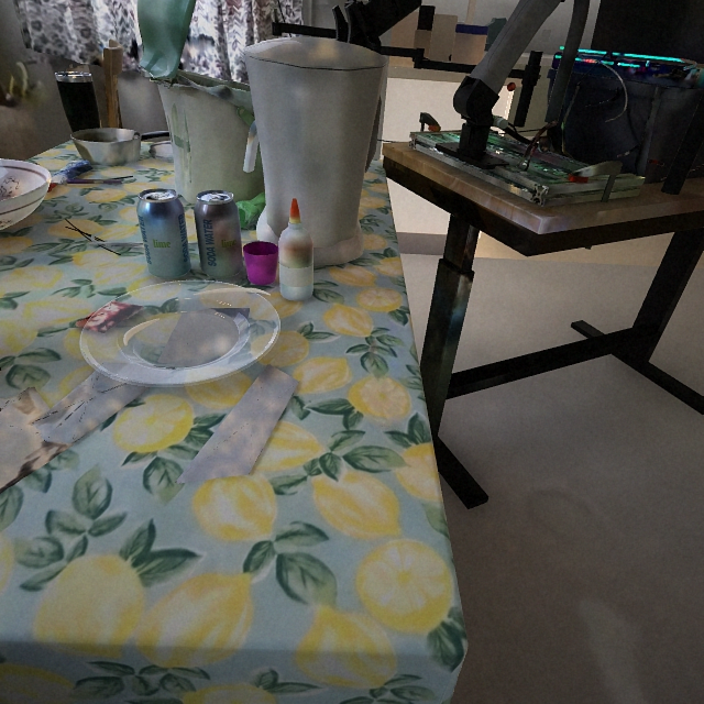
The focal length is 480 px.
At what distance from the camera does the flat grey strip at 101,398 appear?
approximately 50.8 centimetres

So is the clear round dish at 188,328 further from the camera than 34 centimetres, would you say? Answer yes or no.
yes

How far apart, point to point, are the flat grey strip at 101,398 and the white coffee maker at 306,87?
approximately 47.1 centimetres

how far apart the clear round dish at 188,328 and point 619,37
approximately 121.9 centimetres

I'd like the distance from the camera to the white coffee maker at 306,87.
approximately 64.3 centimetres

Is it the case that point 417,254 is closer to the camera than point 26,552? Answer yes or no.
no

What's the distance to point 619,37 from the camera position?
approximately 113.9 centimetres

